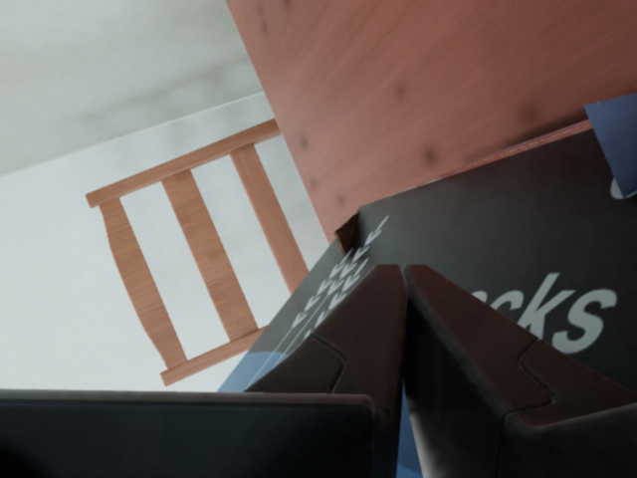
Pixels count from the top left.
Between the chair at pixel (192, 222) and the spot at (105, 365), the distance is 63 centimetres.
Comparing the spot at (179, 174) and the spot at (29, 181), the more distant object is the spot at (29, 181).
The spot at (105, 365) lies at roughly 169 centimetres from the camera.
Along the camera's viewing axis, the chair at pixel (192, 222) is 128 centimetres out.
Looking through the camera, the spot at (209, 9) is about 125 centimetres away.
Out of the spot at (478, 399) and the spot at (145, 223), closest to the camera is the spot at (478, 399).
